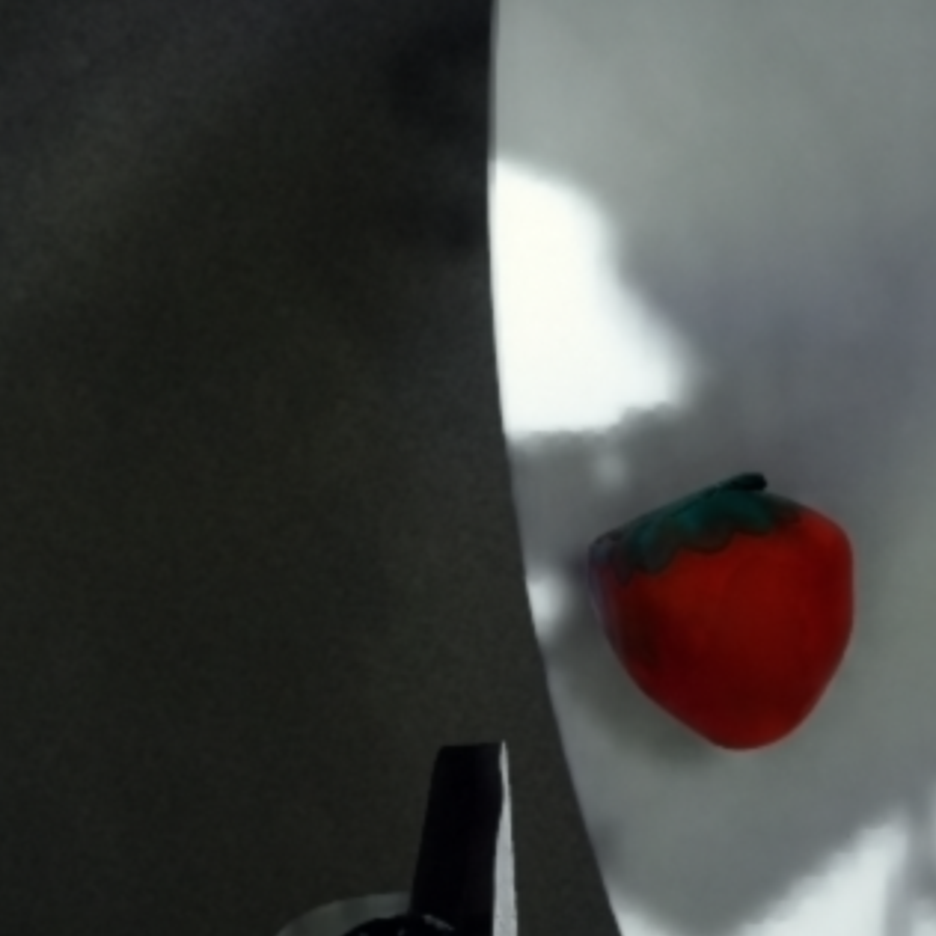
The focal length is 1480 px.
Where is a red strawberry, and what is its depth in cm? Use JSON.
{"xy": [729, 583], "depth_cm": 25.8}
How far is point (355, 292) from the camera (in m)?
1.020
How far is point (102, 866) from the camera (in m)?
1.107
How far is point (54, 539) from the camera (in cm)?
105.5
